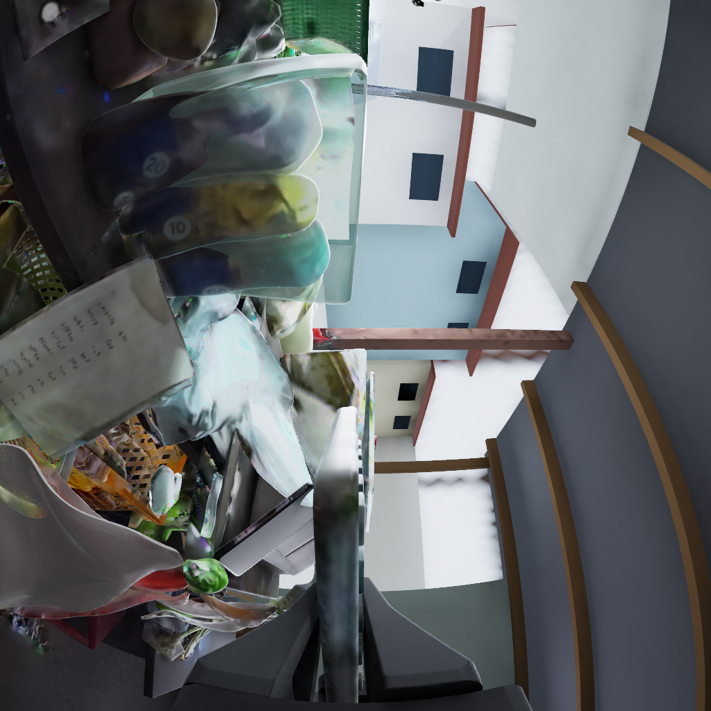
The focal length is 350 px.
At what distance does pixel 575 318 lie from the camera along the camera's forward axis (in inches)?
65.53

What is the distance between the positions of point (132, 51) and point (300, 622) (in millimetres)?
430

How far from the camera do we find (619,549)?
1.119m

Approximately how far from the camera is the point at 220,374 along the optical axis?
1.352 ft

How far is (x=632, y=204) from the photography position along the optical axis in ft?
3.586

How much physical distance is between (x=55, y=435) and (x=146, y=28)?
1.276 feet

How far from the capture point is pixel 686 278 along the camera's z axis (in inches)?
33.66

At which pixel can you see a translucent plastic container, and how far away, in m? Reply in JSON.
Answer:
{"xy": [250, 148], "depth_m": 0.256}

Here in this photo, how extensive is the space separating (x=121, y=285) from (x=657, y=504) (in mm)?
1708

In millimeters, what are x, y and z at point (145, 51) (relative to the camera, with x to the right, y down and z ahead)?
(-206, -298, 207)

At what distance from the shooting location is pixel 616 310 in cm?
131.0

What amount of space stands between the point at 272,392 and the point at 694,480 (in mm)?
1416

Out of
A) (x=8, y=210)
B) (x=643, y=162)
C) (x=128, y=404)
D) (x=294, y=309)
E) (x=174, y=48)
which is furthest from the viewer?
(x=643, y=162)

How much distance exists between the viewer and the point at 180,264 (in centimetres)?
32.9

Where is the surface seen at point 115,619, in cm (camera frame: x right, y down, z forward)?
(-70.0, 76.9, 64.5)

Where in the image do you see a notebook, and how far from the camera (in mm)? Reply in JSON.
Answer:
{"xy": [123, 362], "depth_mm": 280}

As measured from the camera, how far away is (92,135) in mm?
204

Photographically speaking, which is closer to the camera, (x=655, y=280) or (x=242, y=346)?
(x=242, y=346)

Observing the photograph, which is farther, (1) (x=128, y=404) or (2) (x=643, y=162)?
(2) (x=643, y=162)
